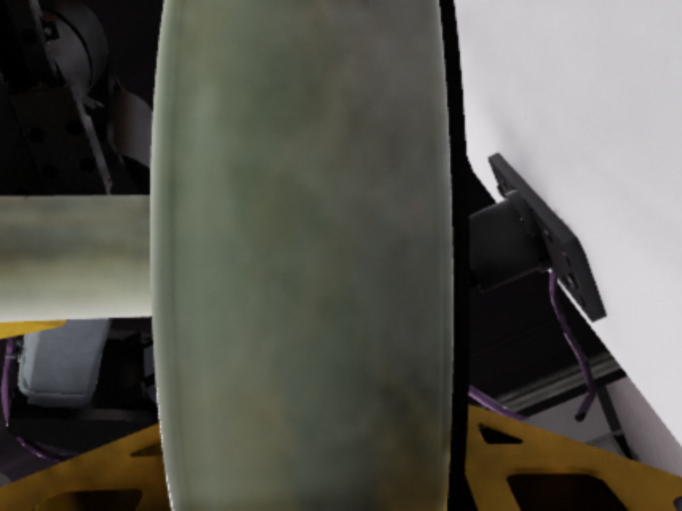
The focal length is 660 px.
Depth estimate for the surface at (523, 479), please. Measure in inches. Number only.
2.9
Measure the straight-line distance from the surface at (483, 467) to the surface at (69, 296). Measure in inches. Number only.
2.7
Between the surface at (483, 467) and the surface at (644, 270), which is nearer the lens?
surface at (483, 467)
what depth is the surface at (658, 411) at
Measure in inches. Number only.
17.1
